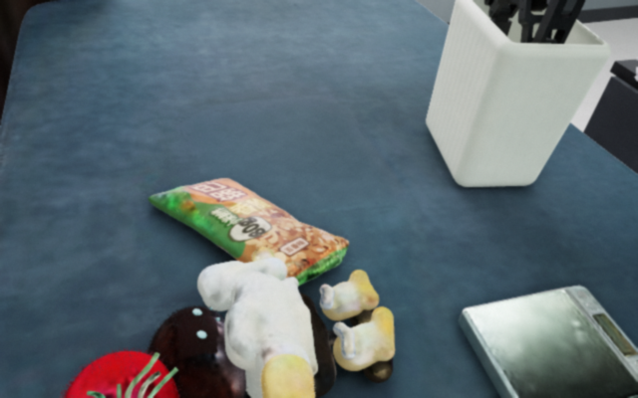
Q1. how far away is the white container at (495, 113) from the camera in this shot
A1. 0.483 metres

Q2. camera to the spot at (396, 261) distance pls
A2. 0.468 metres

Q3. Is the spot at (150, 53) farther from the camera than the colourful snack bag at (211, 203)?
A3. yes

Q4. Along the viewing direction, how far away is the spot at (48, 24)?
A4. 0.797 metres

